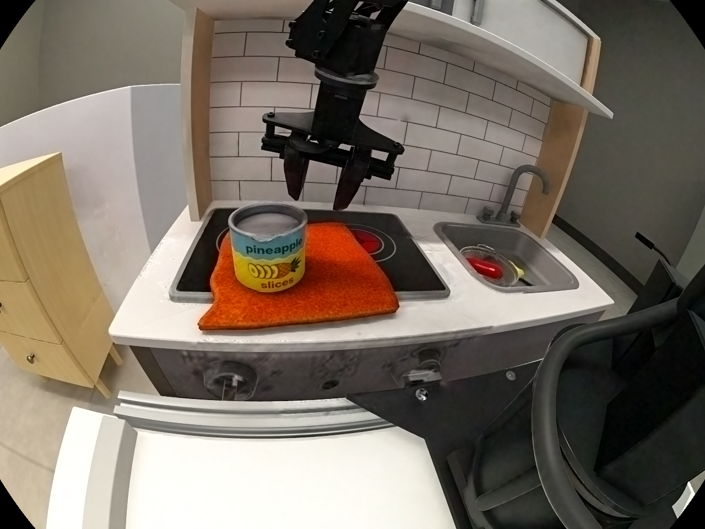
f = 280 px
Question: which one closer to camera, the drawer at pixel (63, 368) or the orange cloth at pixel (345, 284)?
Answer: orange cloth

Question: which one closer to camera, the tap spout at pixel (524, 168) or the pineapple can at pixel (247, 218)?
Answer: pineapple can

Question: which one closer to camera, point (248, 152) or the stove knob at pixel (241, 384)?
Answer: stove knob at pixel (241, 384)

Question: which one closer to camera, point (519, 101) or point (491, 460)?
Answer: point (491, 460)

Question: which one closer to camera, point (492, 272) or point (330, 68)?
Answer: point (330, 68)

